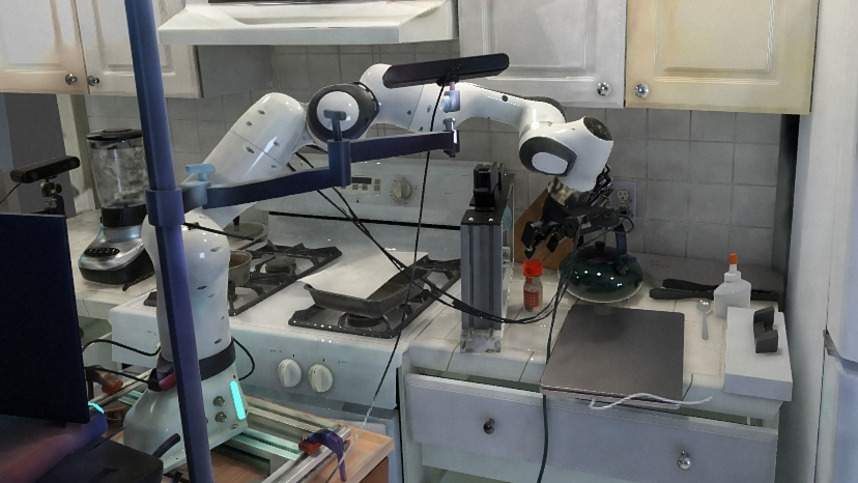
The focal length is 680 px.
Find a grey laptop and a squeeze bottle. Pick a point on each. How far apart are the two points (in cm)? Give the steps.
Grey laptop: pixel (645, 340), depth ~ 136.3 cm
Squeeze bottle: pixel (740, 295), depth ~ 148.0 cm
Gap across the image ~ 23.8 cm
Depth gap = 148.0 - 136.3 = 11.7 cm
Distance = sqrt(gap across the image**2 + depth gap**2) = sqrt(23.8**2 + 11.7**2) = 26.5 cm
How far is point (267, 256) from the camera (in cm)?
202.2
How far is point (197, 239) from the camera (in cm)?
104.8
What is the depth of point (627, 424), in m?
1.25
